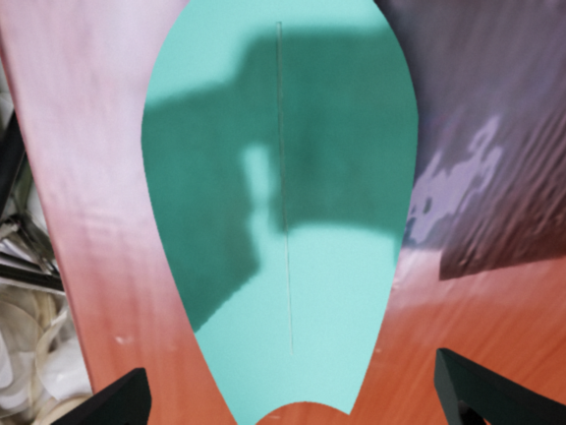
(1) Do the fingers need to come up or go down in the wrist cam's view to aim at the spot at (311,83)?
1) down
2) up
Solution: 2) up
(2) Should the arm shift up or down, in the image from its camera, to be aimed at the spot at (278,141)?
1) up
2) down
Solution: 1) up
(3) Is the spot at (198,333) positioned less than 0.017 m from the arm's fingertips?
1) Yes
2) No
Solution: 2) No
(4) How far is the spot at (278,141) beyond where the jaws currently end, along the gripper axis?
Solution: 0.015 m
(5) How far must the arm move sideways so the gripper is aligned with the spot at (311,83)?
Solution: 0.005 m right
(6) Along the approach direction, how far is the spot at (311,83) past the fingertips?
Solution: 0.009 m
